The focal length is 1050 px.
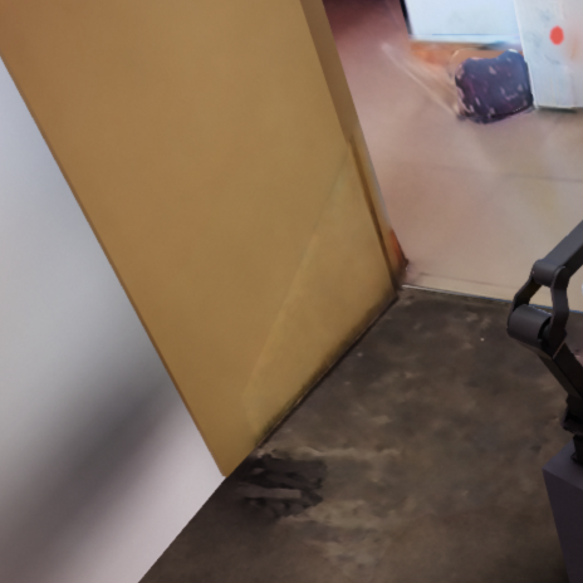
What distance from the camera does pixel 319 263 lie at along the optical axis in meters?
2.904

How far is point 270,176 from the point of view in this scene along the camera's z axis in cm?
271.0

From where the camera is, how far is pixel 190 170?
2.513m

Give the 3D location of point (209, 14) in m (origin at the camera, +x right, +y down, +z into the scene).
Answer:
(-0.181, -0.625, 2.482)

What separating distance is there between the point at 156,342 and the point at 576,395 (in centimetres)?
114.5

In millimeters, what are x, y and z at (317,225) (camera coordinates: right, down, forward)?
(72, -176, 2871)

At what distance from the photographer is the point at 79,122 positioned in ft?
7.463

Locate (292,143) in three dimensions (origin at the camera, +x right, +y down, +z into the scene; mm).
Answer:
(5, -376, 2748)

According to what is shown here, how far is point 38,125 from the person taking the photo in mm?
2217

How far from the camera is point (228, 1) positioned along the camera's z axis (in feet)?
8.258

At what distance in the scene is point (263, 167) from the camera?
8.811 feet

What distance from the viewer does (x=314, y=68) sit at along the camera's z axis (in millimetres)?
2765

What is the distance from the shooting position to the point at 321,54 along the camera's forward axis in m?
2.801
